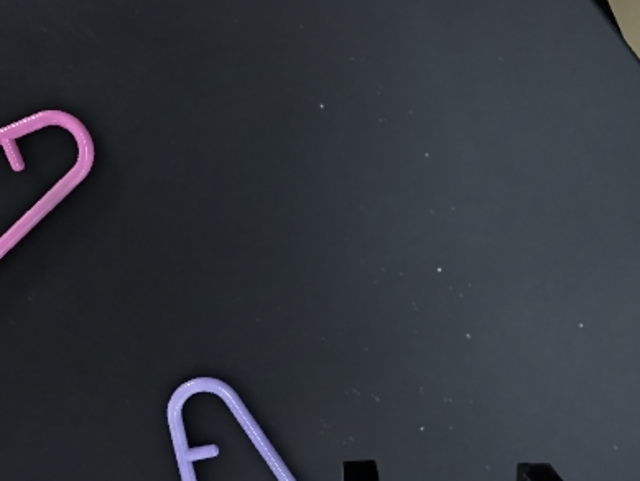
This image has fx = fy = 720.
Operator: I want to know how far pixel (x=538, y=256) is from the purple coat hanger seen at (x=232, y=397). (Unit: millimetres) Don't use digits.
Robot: one hundred sixty-six millimetres
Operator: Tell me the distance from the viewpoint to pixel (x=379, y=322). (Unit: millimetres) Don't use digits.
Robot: three hundred fifty-five millimetres
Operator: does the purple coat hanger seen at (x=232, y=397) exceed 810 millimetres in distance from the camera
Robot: no
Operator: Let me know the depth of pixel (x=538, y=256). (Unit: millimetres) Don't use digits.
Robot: three hundred forty-eight millimetres
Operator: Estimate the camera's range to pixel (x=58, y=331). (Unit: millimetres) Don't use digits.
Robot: three hundred sixty-two millimetres
